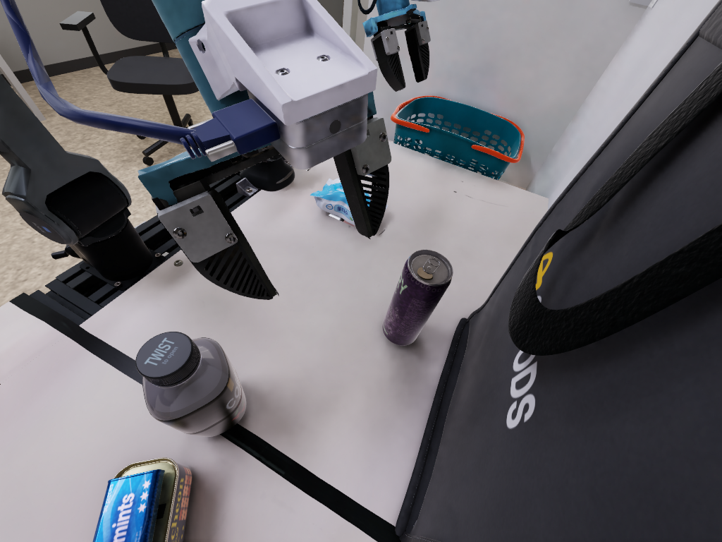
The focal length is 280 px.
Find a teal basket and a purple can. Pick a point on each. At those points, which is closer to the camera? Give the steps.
Teal basket: at (469, 116), depth ≈ 92.4 cm
Purple can: at (420, 272), depth ≈ 31.8 cm
Depths: 31.8 < 92.4
Closer to the camera: purple can
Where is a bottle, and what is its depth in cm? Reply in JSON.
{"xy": [223, 408], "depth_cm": 27.0}
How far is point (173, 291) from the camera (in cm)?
43.5
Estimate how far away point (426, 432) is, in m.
0.35
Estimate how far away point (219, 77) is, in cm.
14.2
